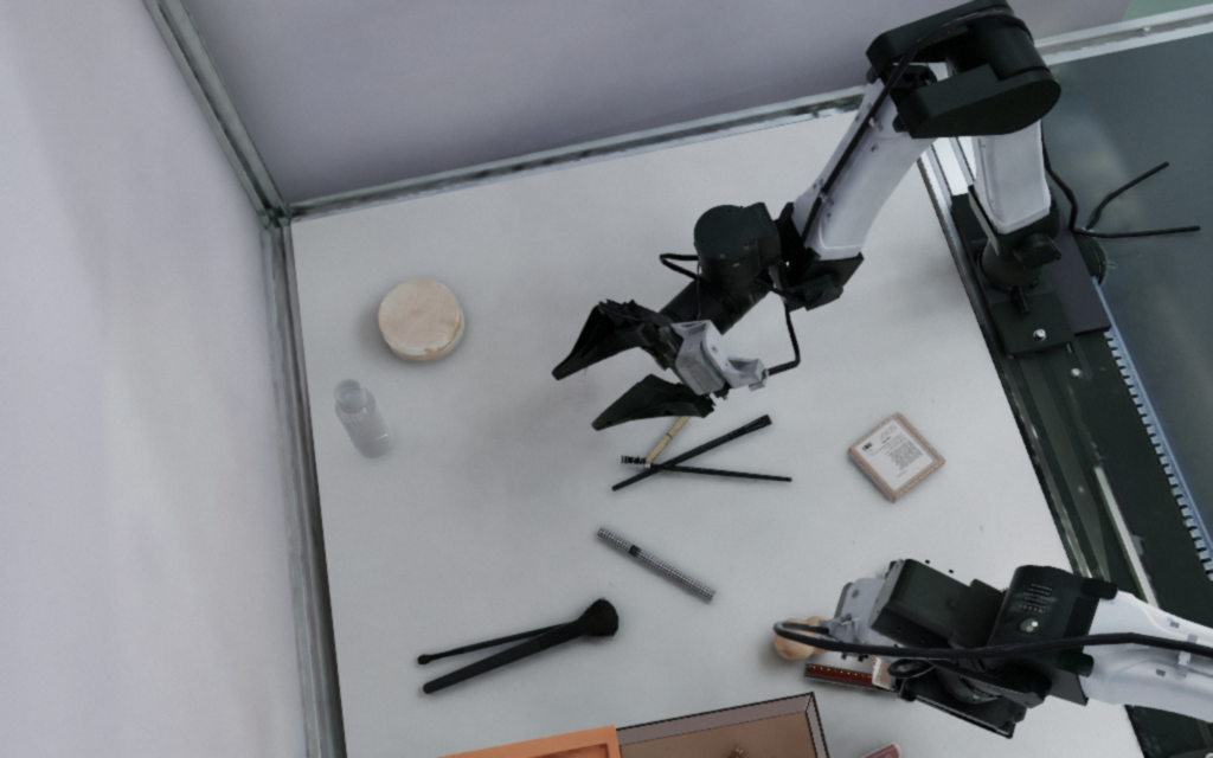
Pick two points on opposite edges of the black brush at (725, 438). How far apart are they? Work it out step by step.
Actual size ≈ 11.3 cm
Edge pixels: (670, 465), (769, 418)
Size in the image = √((769 − 670)² + (465 − 418)²) = 110 px
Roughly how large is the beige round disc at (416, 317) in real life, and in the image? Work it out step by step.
Actual size ≈ 8.7 cm
Edge pixels: (378, 317), (459, 317)
Size in the image = 459 − 378 = 81 px
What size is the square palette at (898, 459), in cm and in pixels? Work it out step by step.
Actual size ≈ 7.1 cm
Edge pixels: (871, 430), (920, 483)
Size in the image = √((920 − 871)² + (483 − 430)²) = 72 px
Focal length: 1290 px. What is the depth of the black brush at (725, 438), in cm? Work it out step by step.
Depth = focal length × actual size ÷ size in the image = 1290 × 11.3 ÷ 110 = 132.5 cm
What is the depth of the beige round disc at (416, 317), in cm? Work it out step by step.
Depth = focal length × actual size ÷ size in the image = 1290 × 8.7 ÷ 81 = 138.6 cm
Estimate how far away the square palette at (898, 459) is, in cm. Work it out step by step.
Depth = focal length × actual size ÷ size in the image = 1290 × 7.1 ÷ 72 = 127.2 cm
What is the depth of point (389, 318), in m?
1.367
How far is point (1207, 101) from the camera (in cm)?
146.2
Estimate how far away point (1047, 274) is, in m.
1.358
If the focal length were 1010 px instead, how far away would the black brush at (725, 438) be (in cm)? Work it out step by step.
Depth = focal length × actual size ÷ size in the image = 1010 × 11.3 ÷ 110 = 103.8 cm
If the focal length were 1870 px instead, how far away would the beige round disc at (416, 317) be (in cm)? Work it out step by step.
Depth = focal length × actual size ÷ size in the image = 1870 × 8.7 ÷ 81 = 200.9 cm
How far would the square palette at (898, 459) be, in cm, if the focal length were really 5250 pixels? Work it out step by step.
Depth = focal length × actual size ÷ size in the image = 5250 × 7.1 ÷ 72 = 517.7 cm
